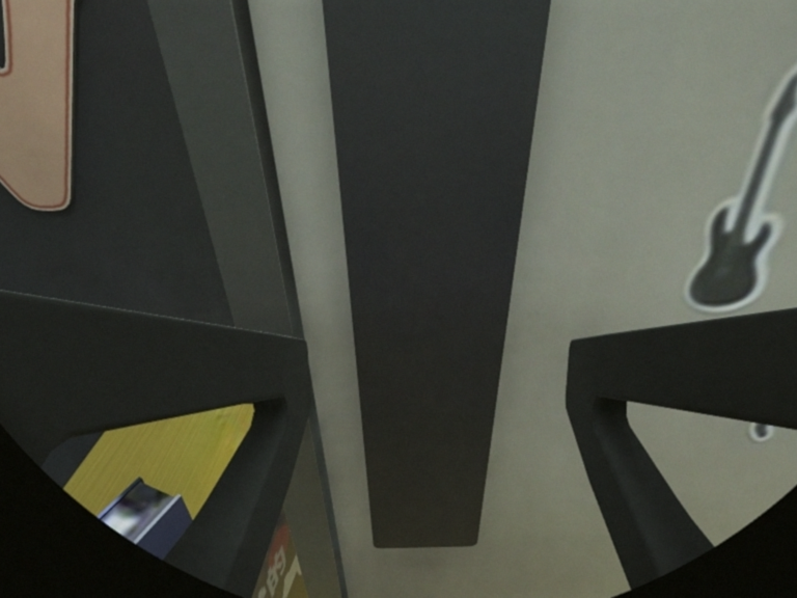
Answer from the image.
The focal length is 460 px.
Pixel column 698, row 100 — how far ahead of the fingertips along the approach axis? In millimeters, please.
20 millimeters along the approach axis.
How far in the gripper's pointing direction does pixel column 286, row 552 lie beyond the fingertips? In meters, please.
Still 0.238 meters.
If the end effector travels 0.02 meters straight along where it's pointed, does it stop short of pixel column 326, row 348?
Yes.
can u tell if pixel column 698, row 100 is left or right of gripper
Right, that's it.
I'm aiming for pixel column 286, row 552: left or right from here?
From what I can see, left.
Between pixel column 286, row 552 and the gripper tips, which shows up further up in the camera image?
In the camera image, the gripper tips appear further up.
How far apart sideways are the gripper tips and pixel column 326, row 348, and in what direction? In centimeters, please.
3.1 centimeters left to line up with pixel column 326, row 348.
